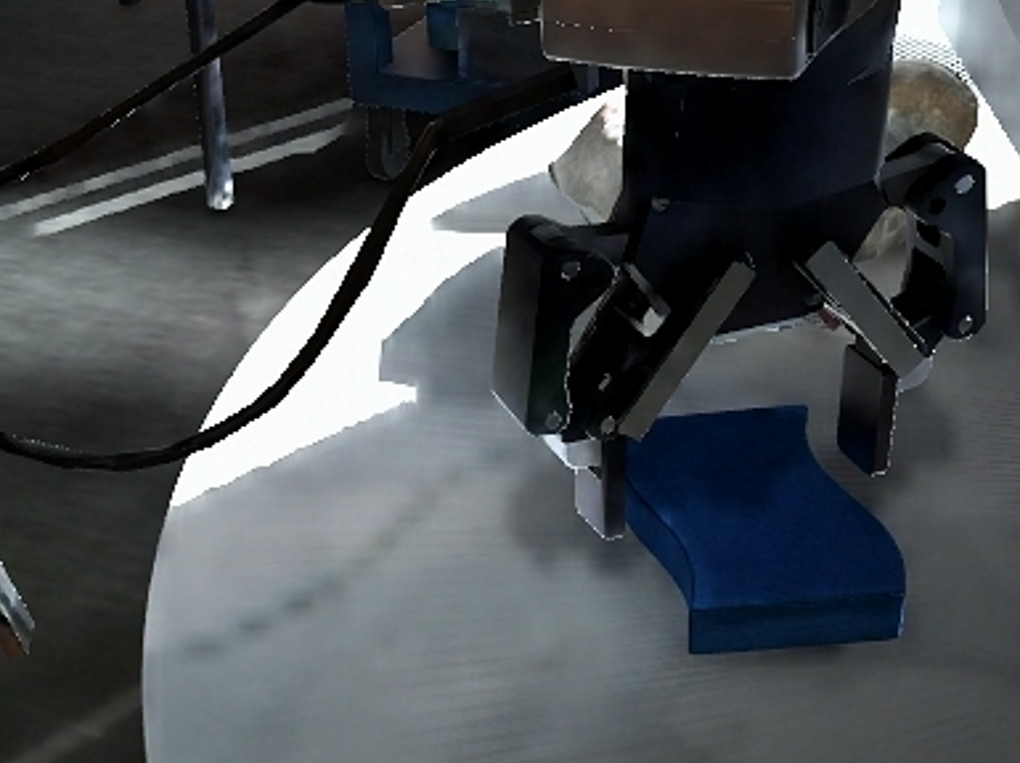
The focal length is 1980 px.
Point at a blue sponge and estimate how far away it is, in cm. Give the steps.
Position in the image: (798, 568)
Opposite edges: (638, 538), (878, 519)
Size in the image = sqrt((878 - 638)^2 + (538 - 519)^2) = 241 px
Actual size ≈ 7.4 cm
Depth = focal length * actual size / size in the image = 1980 * 7.4 / 241 = 60.8 cm
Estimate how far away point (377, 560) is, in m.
0.645
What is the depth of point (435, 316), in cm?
78.1
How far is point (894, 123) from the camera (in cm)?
77.4
